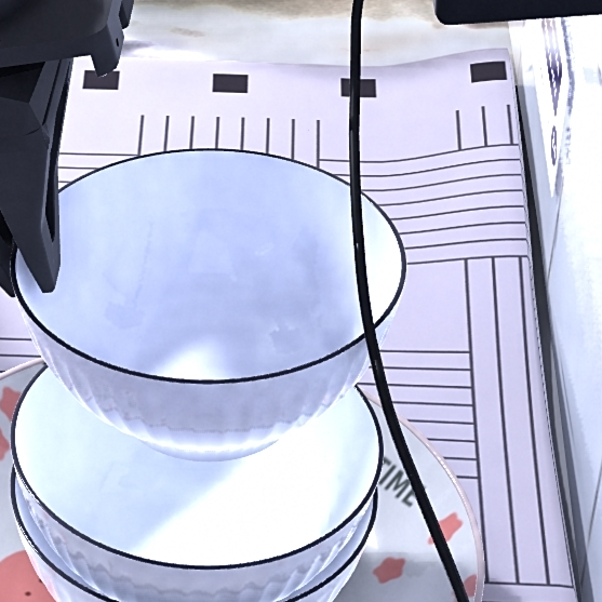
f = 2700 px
Depth to the black power cable at (355, 47), please.
[A] 31.2 inches
[B] 19.2 inches
-> A
how much behind the spot at pixel (297, 319) is the spot at pixel (225, 43)
[A] 7.2 inches
[B] 21.6 inches
[C] 15.0 inches
[D] 10.4 inches
-> C
Camera-wise, the spot at pixel (480, 328) or the spot at pixel (379, 311), which is closer?
[A] the spot at pixel (379, 311)
[B] the spot at pixel (480, 328)
-> A
How far away does the spot at pixel (456, 80) sit from the point where this was shot?
[A] 46.2 inches
[B] 32.1 inches
-> A
